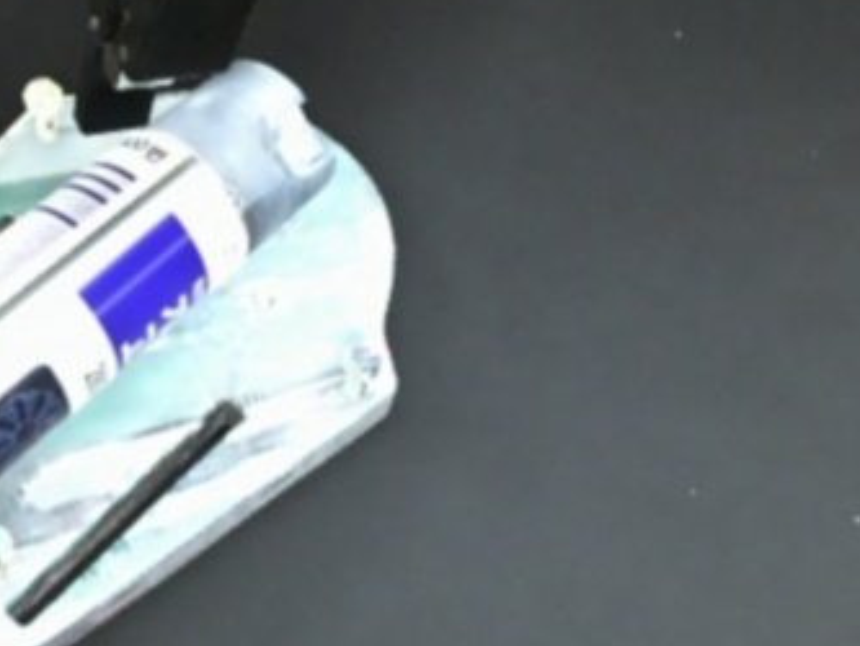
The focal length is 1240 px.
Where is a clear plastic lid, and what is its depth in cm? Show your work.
Pixel: (282, 153)
Opposite edges: (199, 85), (301, 208)
Size in pixels = √((301 − 199)² + (208 − 85)²) = 160 px
Real size ≈ 5.7 cm
Depth = focal length × real size / size in pixels = 1240 × 5.7 / 160 = 44.2 cm
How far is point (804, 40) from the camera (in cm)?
61.3
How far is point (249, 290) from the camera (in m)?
0.462
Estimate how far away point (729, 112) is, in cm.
57.9
